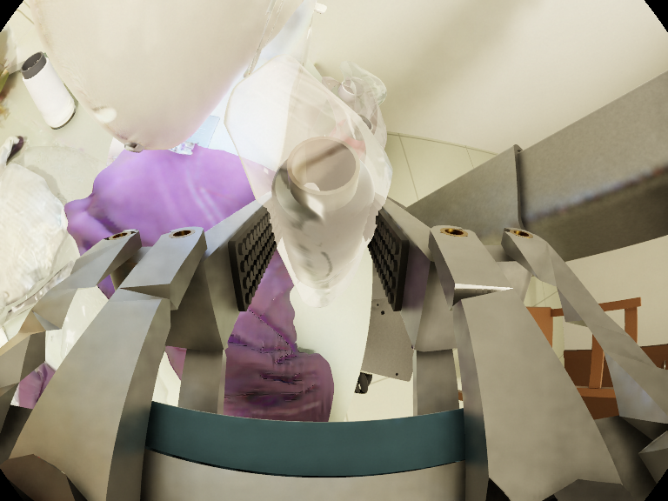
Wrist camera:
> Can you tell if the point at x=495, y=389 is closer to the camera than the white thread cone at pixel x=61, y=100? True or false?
True.
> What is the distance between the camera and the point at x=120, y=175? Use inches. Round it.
7 inches.
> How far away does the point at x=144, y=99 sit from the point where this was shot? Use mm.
81 millimeters.
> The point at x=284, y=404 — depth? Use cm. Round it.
23 centimeters.
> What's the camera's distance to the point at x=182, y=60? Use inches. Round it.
3 inches.
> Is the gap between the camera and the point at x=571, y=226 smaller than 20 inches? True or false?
True.
